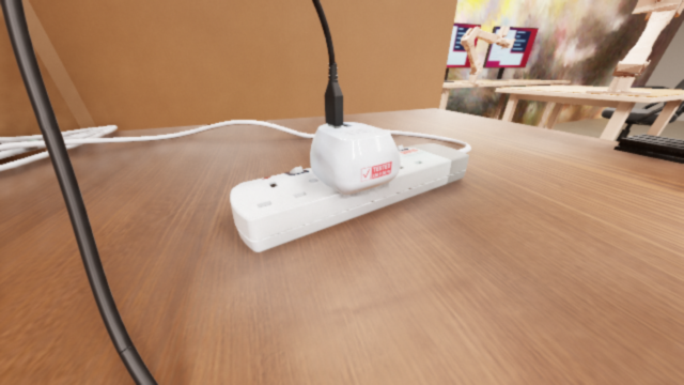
### Work out how far the white charger plug seen at column 344, row 163 is from the camera's viewpoint.
0.122 m

### Pick the farther one: the spot at pixel column 254, row 44 or the black usb plug seen at column 330, row 97.
the spot at pixel column 254, row 44

### What's the z-distance of the black charging cable seen at column 100, row 281 from the camera?
0.067 m

### Find the depth of the white power strip seen at column 259, row 211.
0.123 m

### For this photo, is the spot at pixel column 268, row 173 or the spot at pixel column 357, row 128 closer to the camera?
the spot at pixel column 357, row 128

### Distance of the spot at pixel column 602, row 327 from the lens?
0.091 m

### Straight-line distance, the black charging cable seen at column 100, row 281 to the black usb plug seen at column 330, row 97?
0.134 m

